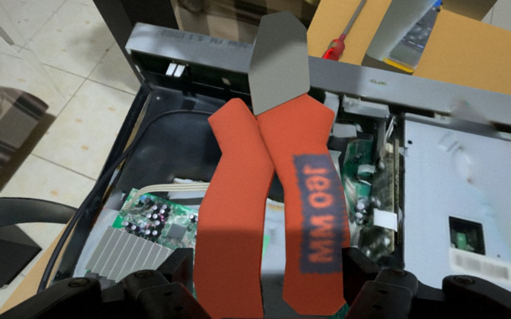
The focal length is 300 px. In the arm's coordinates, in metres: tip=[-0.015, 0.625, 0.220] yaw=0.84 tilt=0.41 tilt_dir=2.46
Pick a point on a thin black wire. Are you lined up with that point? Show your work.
Thin black wire: at (43, 285)
Where the gripper would land: (264, 276)
Error right in the image ≈ -0.169 m
Error up in the image ≈ -0.008 m
Image right, in the arm's axes = (cos(yaw), sin(yaw)) = (cos(0.84), sin(0.84)) = (0.667, 0.745)
Image up, in the arm's axes = (-sin(yaw), cos(yaw)) = (-0.745, 0.667)
Move = error right · image right + error up · image up = -0.169 · (0.667, 0.745) + (-0.008) · (-0.745, 0.667) = (-0.107, -0.131) m
Target = tip + move = (-0.015, 0.625) + (-0.107, -0.131) = (-0.122, 0.494) m
Distance to move = √((-0.107)² + (-0.131)²) = 0.169 m
Lined up (within 0.02 m)? 0.169 ≥ 0.02, so no
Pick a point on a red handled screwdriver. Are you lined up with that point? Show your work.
Red handled screwdriver: at (332, 52)
Where the gripper would land: (264, 276)
Error right in the image ≈ 0.110 m
Error up in the image ≈ 0.325 m
Image right, in the arm's axes = (cos(yaw), sin(yaw)) = (cos(0.84), sin(0.84)) = (0.667, 0.745)
Image up, in the arm's axes = (-sin(yaw), cos(yaw)) = (-0.745, 0.667)
Move = error right · image right + error up · image up = 0.110 · (0.667, 0.745) + 0.325 · (-0.745, 0.667) = (-0.169, 0.299) m
Target = tip + move = (-0.015, 0.625) + (-0.169, 0.299) = (-0.184, 0.924) m
Distance to move = √((-0.169)² + 0.299²) = 0.343 m
Lined up (within 0.02 m)? 0.343 ≥ 0.02, so no
